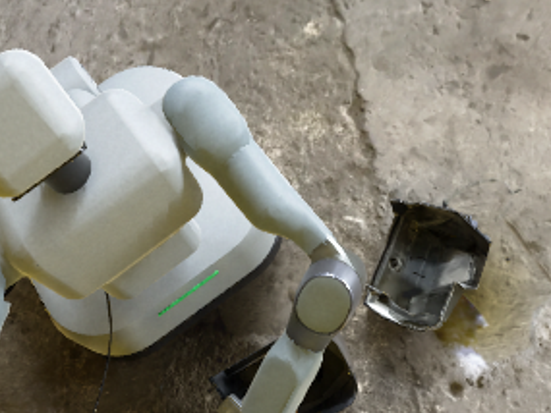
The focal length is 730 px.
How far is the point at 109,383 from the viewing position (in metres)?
1.77

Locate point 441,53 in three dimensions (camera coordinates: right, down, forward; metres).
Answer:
(0.431, -0.405, 1.942)

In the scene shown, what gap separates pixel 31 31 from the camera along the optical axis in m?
2.21

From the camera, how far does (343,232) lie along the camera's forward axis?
1810 mm

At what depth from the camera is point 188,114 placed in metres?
1.09

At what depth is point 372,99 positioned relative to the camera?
6.316 ft

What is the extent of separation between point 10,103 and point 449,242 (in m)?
1.19

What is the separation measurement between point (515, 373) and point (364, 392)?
0.31 metres

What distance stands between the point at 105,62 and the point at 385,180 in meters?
0.90

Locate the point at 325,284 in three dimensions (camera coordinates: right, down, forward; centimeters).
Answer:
(7.2, 11.4, 111.8)

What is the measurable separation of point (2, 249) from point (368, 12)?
1.31 m

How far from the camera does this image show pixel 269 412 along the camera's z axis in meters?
1.23

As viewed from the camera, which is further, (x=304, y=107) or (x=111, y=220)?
(x=304, y=107)

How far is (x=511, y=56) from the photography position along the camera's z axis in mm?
1906

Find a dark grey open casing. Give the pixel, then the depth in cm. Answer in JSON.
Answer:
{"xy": [447, 228], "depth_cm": 172.4}

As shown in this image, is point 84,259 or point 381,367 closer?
point 84,259

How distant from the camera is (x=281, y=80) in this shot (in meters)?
1.99
